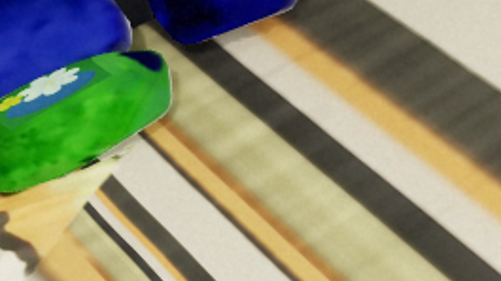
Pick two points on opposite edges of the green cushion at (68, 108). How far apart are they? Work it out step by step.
Actual size ≈ 15.4 cm
Opposite edges: (51, 73), (94, 160)
Size in the image = sqrt((94 - 51)^2 + (160 - 73)^2) = 97 px
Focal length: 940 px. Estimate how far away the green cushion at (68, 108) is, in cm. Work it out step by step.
Depth = focal length * actual size / size in the image = 940 * 15.4 / 97 = 149.2 cm
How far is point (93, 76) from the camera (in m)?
1.475
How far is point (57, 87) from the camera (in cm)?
145.0
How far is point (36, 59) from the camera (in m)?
1.458
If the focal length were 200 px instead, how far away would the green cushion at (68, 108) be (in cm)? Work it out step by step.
Depth = focal length * actual size / size in the image = 200 * 15.4 / 97 = 31.8 cm
